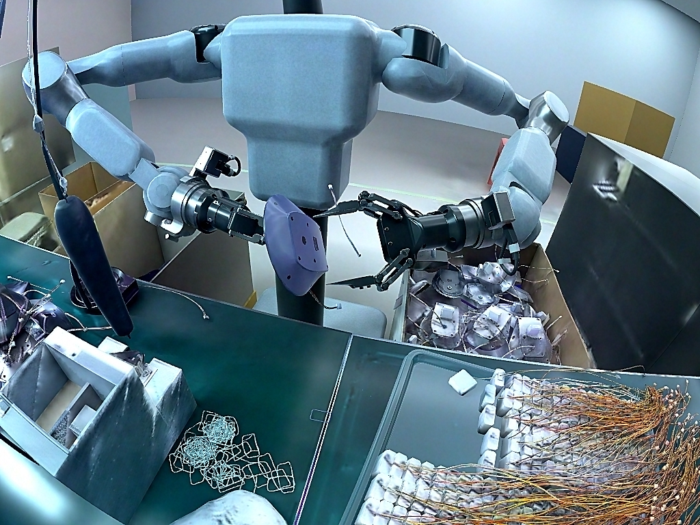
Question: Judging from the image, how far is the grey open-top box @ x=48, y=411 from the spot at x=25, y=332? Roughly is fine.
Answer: 20 centimetres.

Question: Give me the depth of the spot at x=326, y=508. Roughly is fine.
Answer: 32 centimetres.

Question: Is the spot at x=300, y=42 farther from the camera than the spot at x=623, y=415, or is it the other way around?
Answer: The spot at x=300, y=42.

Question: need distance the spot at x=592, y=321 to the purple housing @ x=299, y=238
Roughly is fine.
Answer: 172 centimetres.

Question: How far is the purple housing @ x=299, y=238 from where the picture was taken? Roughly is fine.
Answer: 38 centimetres.

